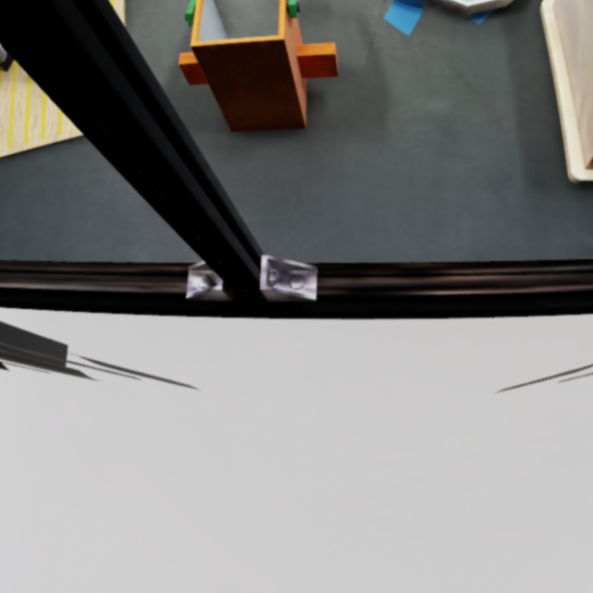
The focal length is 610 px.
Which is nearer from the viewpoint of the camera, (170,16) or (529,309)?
(529,309)

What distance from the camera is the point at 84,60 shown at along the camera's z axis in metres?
0.126

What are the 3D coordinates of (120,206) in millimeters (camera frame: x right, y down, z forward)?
(-121, -61, 404)

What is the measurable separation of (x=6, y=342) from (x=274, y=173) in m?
0.763

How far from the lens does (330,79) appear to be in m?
0.406

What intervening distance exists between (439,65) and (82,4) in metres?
0.325

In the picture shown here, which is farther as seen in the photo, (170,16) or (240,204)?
(170,16)

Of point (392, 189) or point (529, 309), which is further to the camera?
point (392, 189)

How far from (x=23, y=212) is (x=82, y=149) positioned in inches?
2.51

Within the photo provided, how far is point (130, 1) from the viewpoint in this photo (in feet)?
1.463

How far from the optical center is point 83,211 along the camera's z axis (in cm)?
40.7

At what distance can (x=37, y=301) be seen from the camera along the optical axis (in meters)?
0.397

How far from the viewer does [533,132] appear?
0.379 m

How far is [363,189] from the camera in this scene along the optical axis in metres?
0.385

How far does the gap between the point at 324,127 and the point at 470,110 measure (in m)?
0.100

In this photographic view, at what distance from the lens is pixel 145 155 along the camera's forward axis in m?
0.176

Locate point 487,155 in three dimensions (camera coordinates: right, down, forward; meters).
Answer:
(0.126, -0.090, 0.379)
